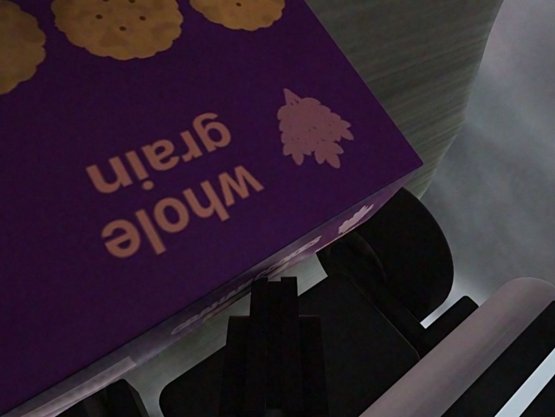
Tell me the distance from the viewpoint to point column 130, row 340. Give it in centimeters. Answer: approximately 8.4cm
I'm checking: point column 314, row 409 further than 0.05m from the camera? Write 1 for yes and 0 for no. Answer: 1
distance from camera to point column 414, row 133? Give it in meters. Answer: approximately 0.564m
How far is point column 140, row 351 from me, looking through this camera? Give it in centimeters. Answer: approximately 9.4cm
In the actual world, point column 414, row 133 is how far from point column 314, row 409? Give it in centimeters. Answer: approximately 53.7cm
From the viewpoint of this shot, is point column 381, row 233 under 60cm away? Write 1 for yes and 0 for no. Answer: 1
